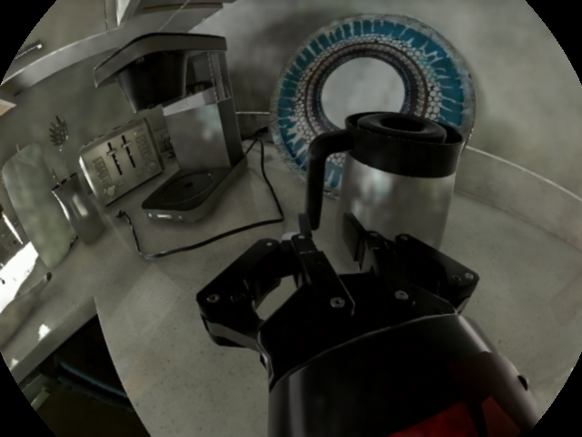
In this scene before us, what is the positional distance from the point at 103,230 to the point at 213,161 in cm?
33.0

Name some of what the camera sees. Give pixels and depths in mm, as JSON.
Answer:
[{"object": "black power cord", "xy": [266, 222], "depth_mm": 321}, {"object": "grey tapered tube", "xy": [49, 277], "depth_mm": 259}, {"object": "metal utensil holder", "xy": [74, 207], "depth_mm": 318}, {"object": "paper towel roll", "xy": [44, 217], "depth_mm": 287}, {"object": "slotted serving spoon", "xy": [63, 125], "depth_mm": 317}, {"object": "silver toaster", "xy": [112, 176], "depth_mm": 480}]

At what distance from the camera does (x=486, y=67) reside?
0.740ft

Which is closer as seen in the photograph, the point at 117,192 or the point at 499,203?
the point at 499,203

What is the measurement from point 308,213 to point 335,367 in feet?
0.695

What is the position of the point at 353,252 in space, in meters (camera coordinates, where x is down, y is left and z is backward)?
(0.023, -0.042, -0.144)

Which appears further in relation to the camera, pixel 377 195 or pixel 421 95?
pixel 421 95

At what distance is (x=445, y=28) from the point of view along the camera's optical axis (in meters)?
0.235

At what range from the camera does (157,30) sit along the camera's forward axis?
1.671ft

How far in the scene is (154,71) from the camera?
0.249 metres

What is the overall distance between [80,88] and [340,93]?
0.914 metres

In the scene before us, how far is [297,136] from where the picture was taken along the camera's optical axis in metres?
0.448

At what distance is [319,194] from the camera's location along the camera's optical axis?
228mm

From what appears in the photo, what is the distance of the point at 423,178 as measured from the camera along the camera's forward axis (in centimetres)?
16.9

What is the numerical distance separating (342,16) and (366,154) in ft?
1.435

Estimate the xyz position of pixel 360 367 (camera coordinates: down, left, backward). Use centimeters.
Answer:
(2.9, -1.3, -3.4)

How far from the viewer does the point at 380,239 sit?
120 millimetres

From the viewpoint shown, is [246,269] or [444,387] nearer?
[444,387]
